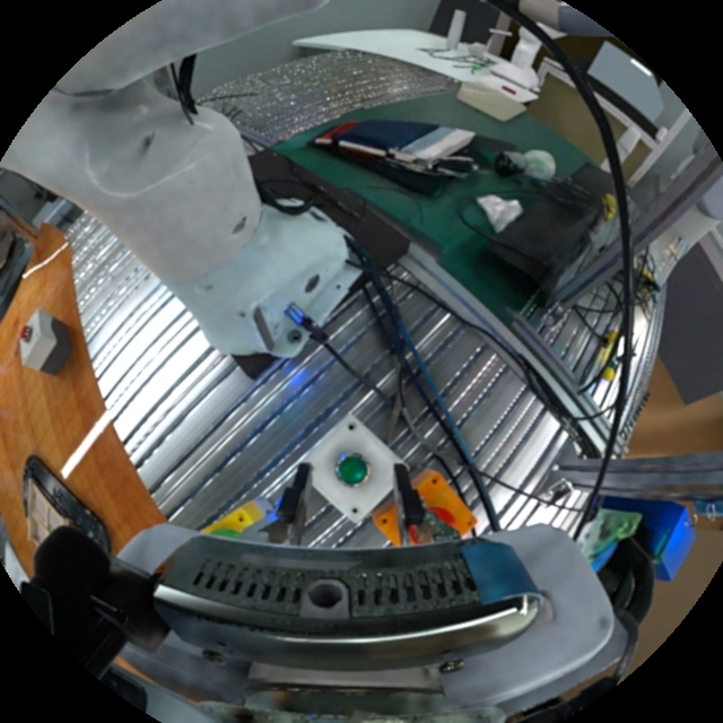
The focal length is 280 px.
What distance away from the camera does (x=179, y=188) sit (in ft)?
0.356

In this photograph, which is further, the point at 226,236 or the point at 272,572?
the point at 226,236

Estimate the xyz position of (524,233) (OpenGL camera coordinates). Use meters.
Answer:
(0.307, 0.241, -0.436)

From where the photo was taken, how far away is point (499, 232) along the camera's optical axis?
43.0 centimetres

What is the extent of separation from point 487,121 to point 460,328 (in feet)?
2.548

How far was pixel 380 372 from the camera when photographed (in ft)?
1.072

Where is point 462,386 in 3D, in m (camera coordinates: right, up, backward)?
(0.121, -0.030, -0.325)

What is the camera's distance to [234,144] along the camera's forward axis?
0.407 ft

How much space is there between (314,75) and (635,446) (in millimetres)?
2344

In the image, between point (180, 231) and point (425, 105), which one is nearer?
point (180, 231)

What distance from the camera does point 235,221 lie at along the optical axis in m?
0.160

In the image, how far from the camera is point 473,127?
1.869ft

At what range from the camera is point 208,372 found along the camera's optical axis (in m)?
0.322

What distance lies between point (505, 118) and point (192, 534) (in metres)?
1.137

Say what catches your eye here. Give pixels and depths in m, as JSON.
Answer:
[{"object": "crumpled tissue", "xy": [496, 206], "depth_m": 0.435}, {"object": "white box", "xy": [337, 469], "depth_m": 0.216}]

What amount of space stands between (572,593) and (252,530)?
0.140 metres

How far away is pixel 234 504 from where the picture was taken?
0.913 feet

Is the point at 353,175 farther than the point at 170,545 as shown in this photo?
Yes
